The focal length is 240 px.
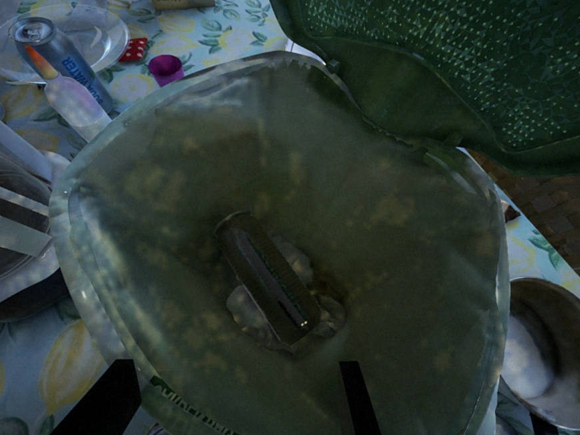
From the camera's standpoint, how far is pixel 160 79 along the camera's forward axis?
0.420m

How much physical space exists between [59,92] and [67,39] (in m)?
0.091

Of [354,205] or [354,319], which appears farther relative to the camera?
[354,319]

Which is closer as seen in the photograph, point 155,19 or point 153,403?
point 153,403

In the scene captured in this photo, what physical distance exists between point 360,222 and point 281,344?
158 millimetres

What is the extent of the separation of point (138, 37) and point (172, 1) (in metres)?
0.122

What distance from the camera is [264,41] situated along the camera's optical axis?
1.816ft

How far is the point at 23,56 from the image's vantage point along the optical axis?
335 millimetres

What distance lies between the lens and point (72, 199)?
0.153m

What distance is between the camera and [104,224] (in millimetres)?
173

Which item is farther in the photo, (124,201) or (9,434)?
(9,434)

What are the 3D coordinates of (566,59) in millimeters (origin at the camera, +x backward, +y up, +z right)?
(-108, 69, 122)

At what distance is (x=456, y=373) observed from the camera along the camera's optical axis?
0.119 meters

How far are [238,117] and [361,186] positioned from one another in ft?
0.372

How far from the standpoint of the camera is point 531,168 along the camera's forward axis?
132 mm

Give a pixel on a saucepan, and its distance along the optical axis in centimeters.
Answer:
(548, 350), 32.1 centimeters

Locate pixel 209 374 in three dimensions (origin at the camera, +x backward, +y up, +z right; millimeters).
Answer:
(-151, -102, -52)

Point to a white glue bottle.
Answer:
(72,94)

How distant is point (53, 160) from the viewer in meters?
0.342
